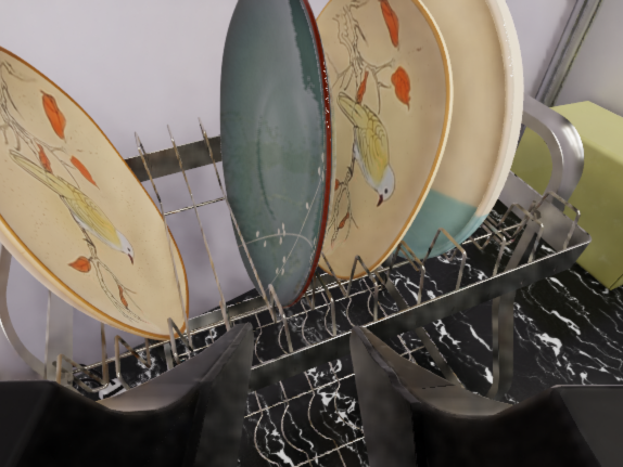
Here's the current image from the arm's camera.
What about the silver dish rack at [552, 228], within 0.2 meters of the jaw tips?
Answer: No
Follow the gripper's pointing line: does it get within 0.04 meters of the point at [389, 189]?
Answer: No
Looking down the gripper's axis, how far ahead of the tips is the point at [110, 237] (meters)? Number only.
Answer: 0.120
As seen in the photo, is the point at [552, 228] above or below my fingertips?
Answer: Above
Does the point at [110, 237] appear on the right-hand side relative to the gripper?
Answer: No
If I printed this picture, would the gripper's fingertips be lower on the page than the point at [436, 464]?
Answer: No
